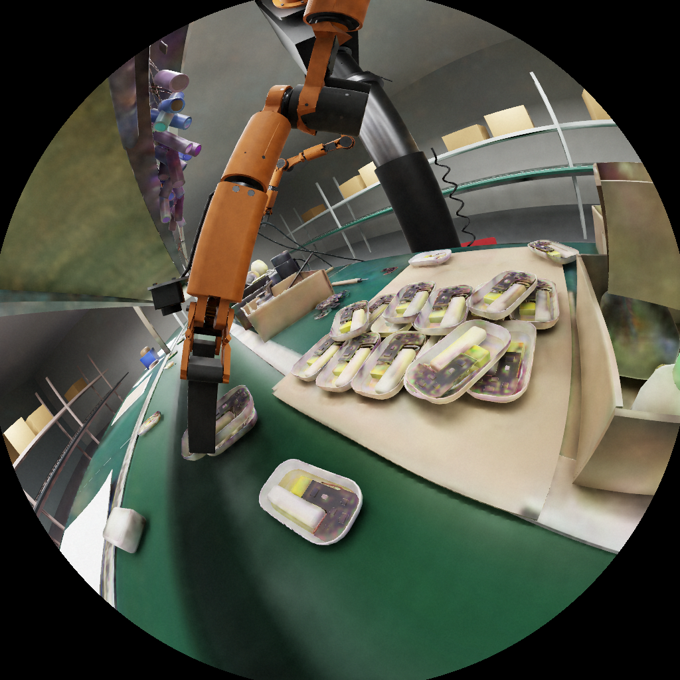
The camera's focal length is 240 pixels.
| dist the white sheet at column 107, row 483 to the white casing at column 305, row 503 | 50cm. |
| the white sheet at column 107, row 483 range from camera | 26cm. |
| the white casing at column 305, row 503 depth from viewpoint | 14cm. |
| camera depth of pixel column 324, row 329 | 40cm. |
| depth reading for pixel column 412, row 248 | 64cm. |
| far object pixel column 278, row 500 vs pixel column 359, row 584 | Pixel column 278, row 500. |
